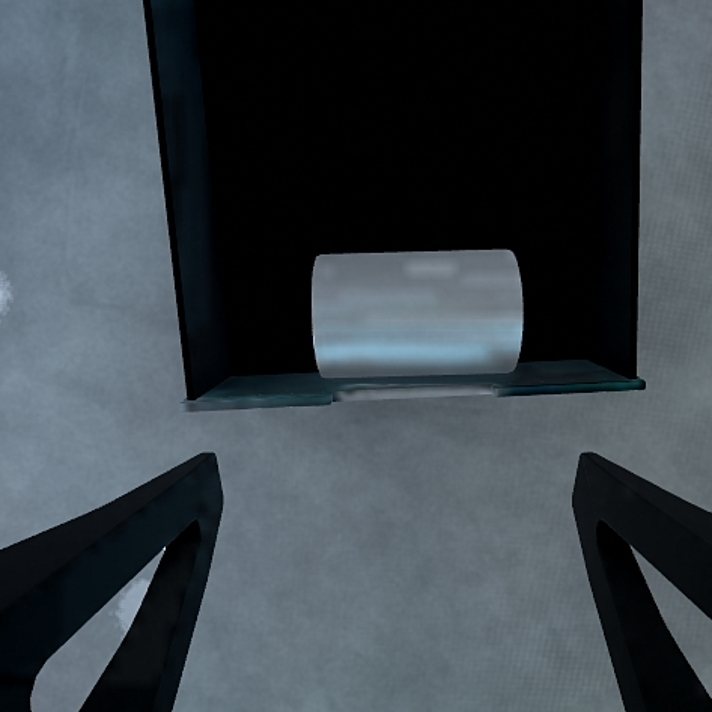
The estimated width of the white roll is 0.037m.
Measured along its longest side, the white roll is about 0.059m.
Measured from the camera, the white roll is 0.159m away.
